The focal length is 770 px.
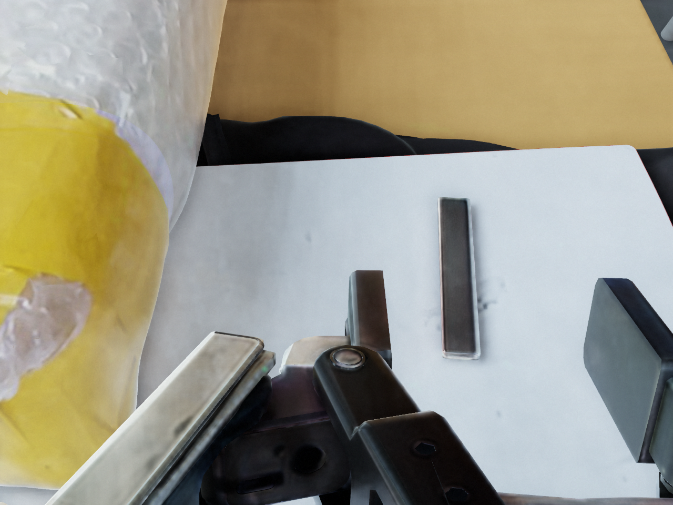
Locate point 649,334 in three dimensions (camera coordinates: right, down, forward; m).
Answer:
(0.057, 0.015, 0.140)

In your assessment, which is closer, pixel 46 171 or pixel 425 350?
pixel 46 171

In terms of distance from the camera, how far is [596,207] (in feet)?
0.827

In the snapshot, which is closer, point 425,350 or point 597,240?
point 425,350

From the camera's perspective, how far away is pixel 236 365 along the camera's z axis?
11.3cm

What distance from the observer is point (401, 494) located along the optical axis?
0.291 ft

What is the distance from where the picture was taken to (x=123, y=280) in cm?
18.3

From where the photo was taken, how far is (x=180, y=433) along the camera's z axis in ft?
0.320

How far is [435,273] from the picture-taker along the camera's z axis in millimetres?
236

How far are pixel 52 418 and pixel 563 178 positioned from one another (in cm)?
17.8

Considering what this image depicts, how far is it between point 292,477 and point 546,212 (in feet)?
0.515

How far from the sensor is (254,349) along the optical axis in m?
0.117

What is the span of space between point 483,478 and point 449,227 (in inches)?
6.15

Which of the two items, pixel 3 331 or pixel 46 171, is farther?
pixel 46 171

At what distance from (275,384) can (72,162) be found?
89 millimetres

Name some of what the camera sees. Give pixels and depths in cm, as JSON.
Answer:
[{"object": "flat metal stick", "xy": [465, 346], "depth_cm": 21.6}]

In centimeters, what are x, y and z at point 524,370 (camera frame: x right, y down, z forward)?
(5.3, 3.3, 21.5)

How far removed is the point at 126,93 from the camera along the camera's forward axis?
20.2 cm
